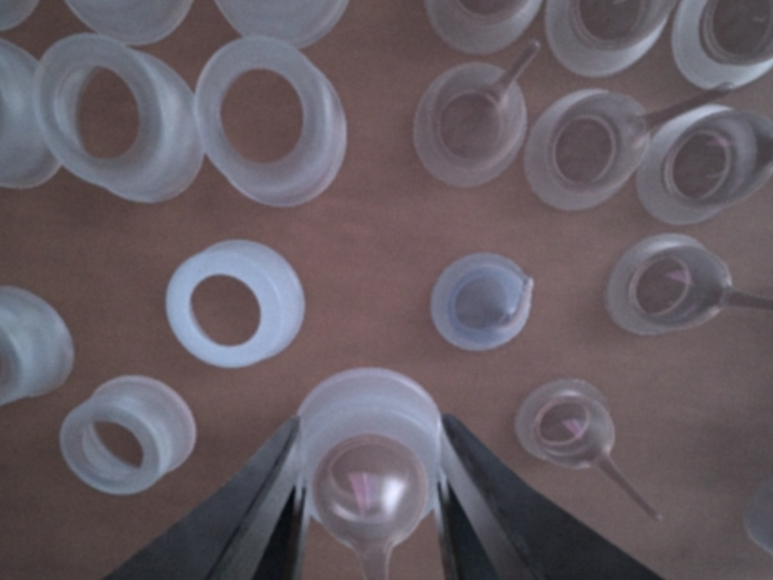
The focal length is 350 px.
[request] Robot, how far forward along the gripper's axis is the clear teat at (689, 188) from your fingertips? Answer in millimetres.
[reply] 39 mm
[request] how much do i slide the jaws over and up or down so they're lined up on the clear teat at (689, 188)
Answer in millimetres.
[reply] Right by 94 mm / up by 58 mm
